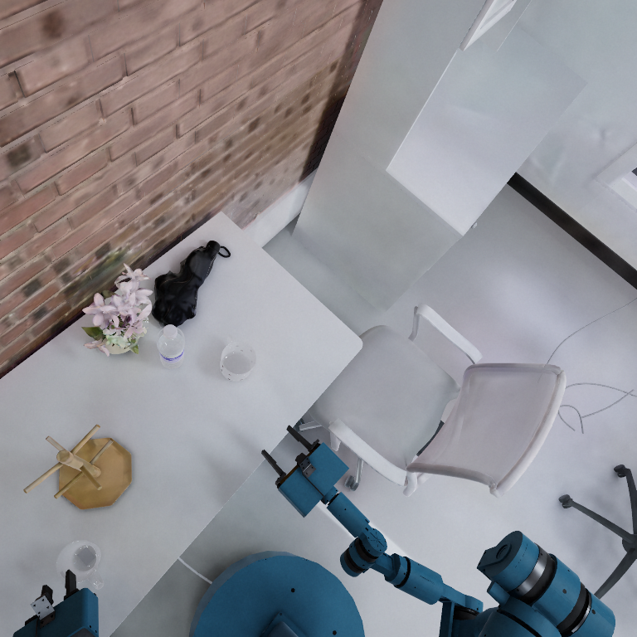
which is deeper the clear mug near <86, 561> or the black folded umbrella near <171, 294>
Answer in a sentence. Measured from the camera, the farther of the clear mug near <86, 561> and the black folded umbrella near <171, 294> is the black folded umbrella.
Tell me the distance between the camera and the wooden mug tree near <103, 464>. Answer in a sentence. The camera is separated from the wooden mug tree near <103, 464> by 1.143 m.
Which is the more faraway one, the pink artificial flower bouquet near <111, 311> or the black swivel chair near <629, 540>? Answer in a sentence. Between the black swivel chair near <629, 540> and the pink artificial flower bouquet near <111, 311>, the one that lies farther from the camera is the black swivel chair.
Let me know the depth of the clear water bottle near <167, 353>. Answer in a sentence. The clear water bottle near <167, 353> sits 1.134 m from the camera.
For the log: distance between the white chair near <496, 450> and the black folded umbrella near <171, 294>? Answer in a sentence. The white chair near <496, 450> and the black folded umbrella near <171, 294> sit about 0.990 m from each other.
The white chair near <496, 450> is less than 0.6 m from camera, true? no
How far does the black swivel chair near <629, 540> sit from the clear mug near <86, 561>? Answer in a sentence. The distance of the clear mug near <86, 561> from the black swivel chair near <629, 540> is about 2.178 m.
